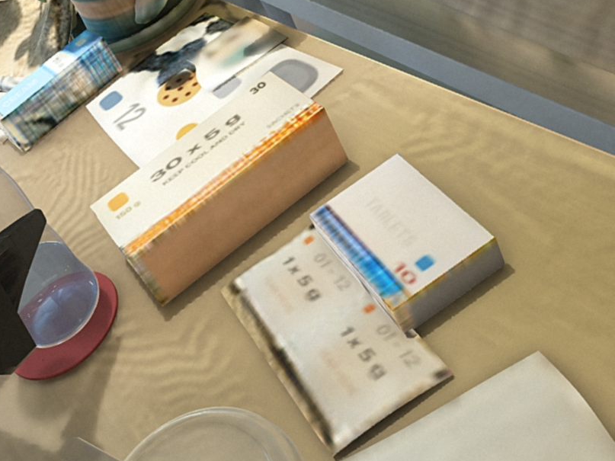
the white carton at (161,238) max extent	16.4 cm
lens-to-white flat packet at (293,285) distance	54.3 cm
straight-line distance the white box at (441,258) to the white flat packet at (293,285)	9.9 cm
